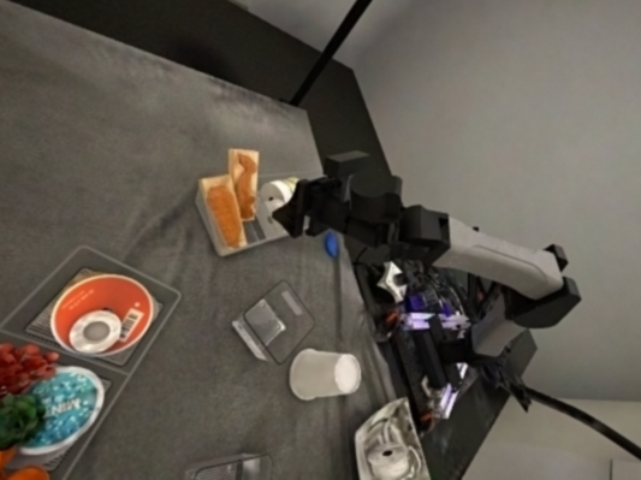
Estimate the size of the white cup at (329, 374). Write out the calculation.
True size ≈ 13.2 cm
Endpoints: (289, 374), (360, 374)
Size in pixels = 360 - 289 = 71 px
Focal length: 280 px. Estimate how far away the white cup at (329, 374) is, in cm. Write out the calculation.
Distance from the camera = focal length × true size / size in pixels = 280 × 13.2 / 71 = 52.1 cm
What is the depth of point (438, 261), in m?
0.415
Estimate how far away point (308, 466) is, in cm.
48.0
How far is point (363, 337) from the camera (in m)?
0.667
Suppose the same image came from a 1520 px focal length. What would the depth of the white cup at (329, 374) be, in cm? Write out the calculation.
Distance from the camera = focal length × true size / size in pixels = 1520 × 13.2 / 71 = 282.6 cm
